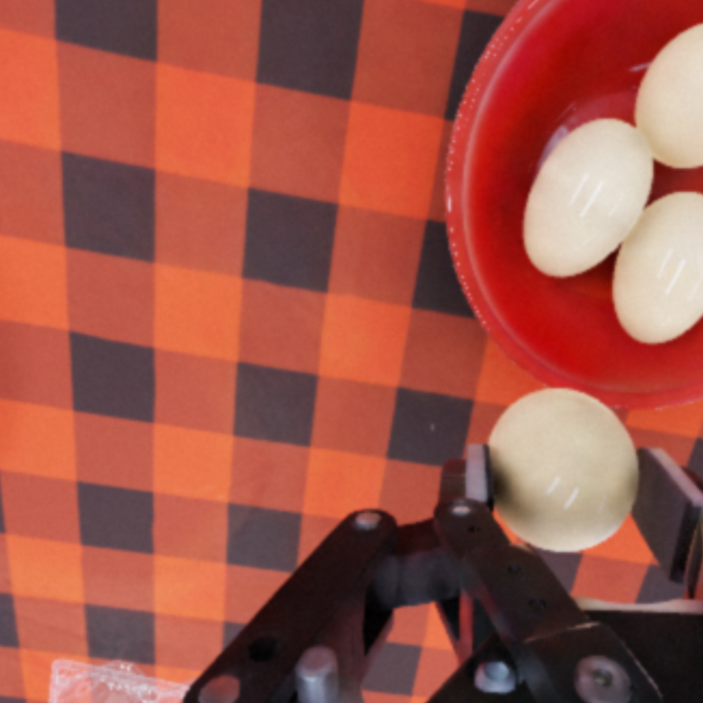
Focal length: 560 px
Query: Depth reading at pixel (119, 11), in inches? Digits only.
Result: 10.9
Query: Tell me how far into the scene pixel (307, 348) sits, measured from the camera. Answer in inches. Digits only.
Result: 11.5
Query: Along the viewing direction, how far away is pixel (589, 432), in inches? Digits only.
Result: 5.3
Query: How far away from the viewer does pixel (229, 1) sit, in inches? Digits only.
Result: 10.6
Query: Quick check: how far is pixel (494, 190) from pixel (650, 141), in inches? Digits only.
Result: 2.5
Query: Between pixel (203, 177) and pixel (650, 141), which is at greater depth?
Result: pixel (203, 177)
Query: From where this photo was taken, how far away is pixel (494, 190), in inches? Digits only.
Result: 9.9
